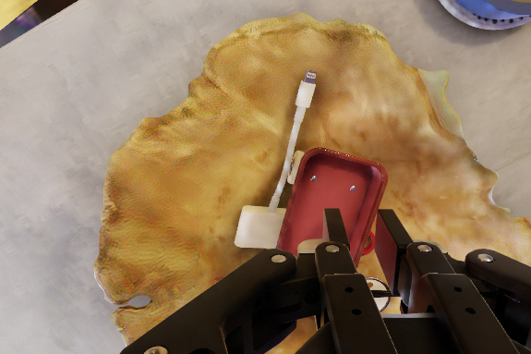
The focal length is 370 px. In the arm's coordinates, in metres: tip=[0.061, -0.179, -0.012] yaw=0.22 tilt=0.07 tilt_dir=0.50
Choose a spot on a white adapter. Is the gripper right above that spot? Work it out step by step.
White adapter: at (253, 226)
Going straight down, the gripper lands at: (338, 193)
Error right in the picture ≈ -0.050 m
Error up in the picture ≈ -0.024 m
Picture right, in the arm's axes = (cos(yaw), sin(yaw)) = (cos(0.22), sin(0.22)) = (0.976, 0.218)
Picture up, in the arm's axes = (-sin(yaw), cos(yaw)) = (-0.218, 0.976)
Move = error right · picture right + error up · picture up = -0.050 · (0.976, 0.218) + (-0.024) · (-0.218, 0.976) = (-0.044, -0.034) m
New position = tip + move = (0.061, -0.179) + (-0.044, -0.034) = (0.017, -0.213) m
Distance to move = √((-0.044)² + (-0.034)²) = 0.056 m
Lined up (within 0.02 m)? 0.056 ≥ 0.02, so no
